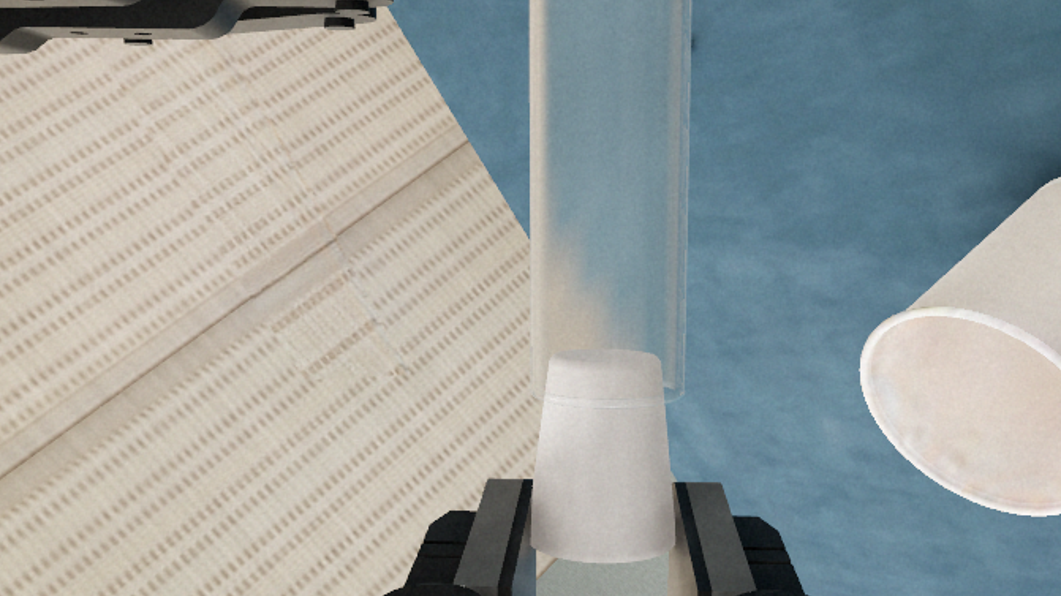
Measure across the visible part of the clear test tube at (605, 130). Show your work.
Actual span ≈ 2.0 cm
Edge pixels: (530, 130), (689, 130)
Span in the image = 689 - 530 = 159 px
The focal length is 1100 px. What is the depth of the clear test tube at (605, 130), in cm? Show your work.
Depth = focal length × actual span / span in the image = 1100 × 2.0 / 159 = 13.8 cm
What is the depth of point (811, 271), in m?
0.451
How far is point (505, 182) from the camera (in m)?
0.560
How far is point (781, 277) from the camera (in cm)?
46.6
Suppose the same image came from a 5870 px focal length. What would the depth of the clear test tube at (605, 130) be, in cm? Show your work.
Depth = focal length × actual span / span in the image = 5870 × 2.0 / 159 = 73.8 cm
